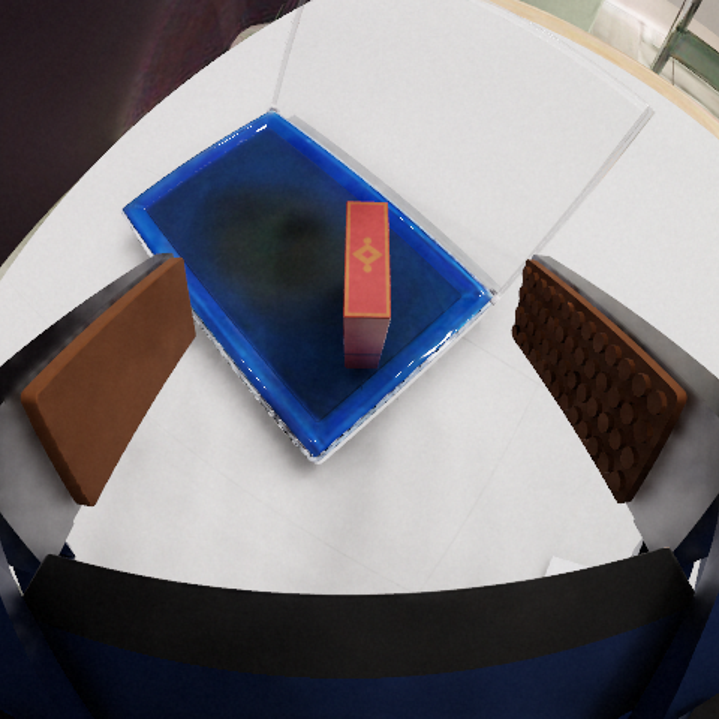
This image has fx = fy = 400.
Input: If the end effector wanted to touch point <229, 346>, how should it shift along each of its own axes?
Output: It's 1.6 in to the left, 1.2 in down and 0.7 in forward in the gripper's frame.
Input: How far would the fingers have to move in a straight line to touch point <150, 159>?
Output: 6.2 in from the fingertips.
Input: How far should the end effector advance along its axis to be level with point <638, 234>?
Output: About 3.2 in.
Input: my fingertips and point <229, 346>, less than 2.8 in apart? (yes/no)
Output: Yes
